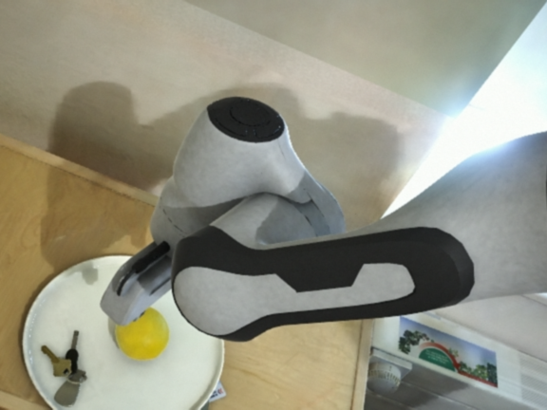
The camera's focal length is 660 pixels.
What's the camera depth reading for the keys at <70, 392>?
Answer: I'd estimate 82.5 cm.
Say how far the keys at <70, 392> is from the spot at pixel <225, 27>.
Answer: It comes to 53.2 cm.
Next, the distance between the spot at pixel <7, 115> and the spot at pixel <66, 129>.
Answer: ~10.8 cm
